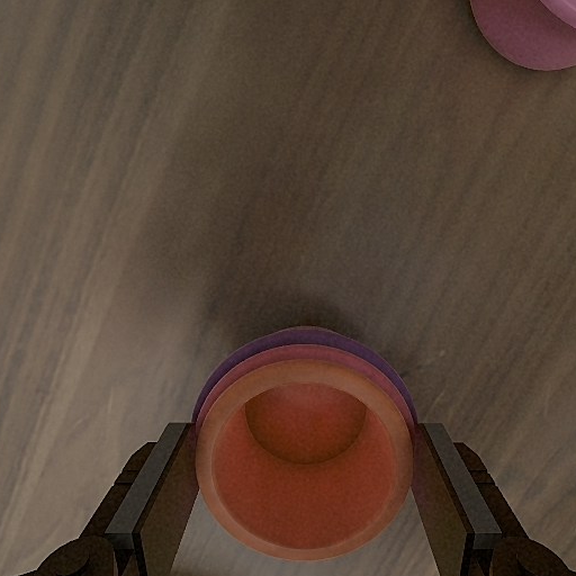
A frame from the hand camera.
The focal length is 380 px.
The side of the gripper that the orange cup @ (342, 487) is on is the right.
